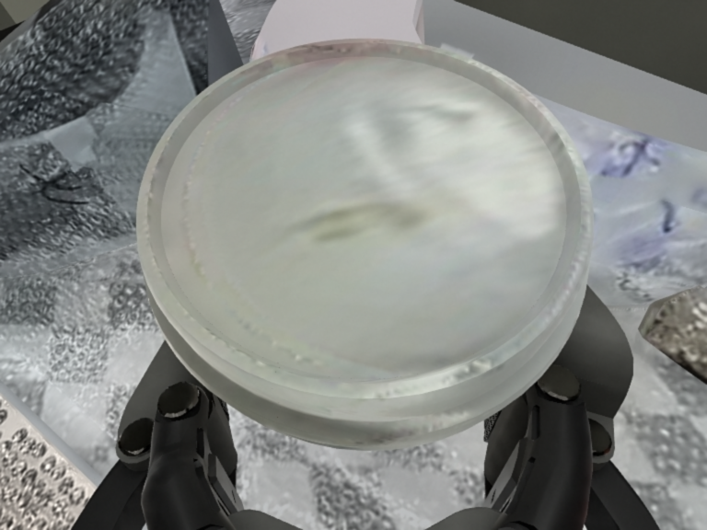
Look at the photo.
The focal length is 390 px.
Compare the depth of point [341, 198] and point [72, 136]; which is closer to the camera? point [341, 198]
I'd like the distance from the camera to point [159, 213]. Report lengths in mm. roughly 68 mm
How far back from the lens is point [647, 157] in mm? roughly 179 mm
